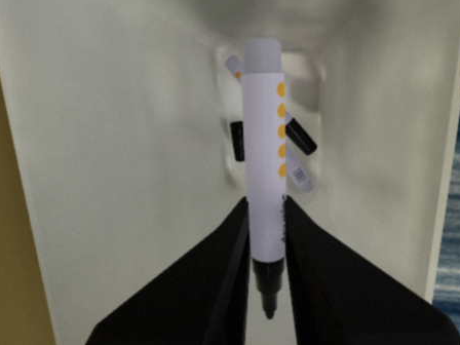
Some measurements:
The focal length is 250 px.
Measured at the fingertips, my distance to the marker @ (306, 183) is one hundred sixty-five millimetres.
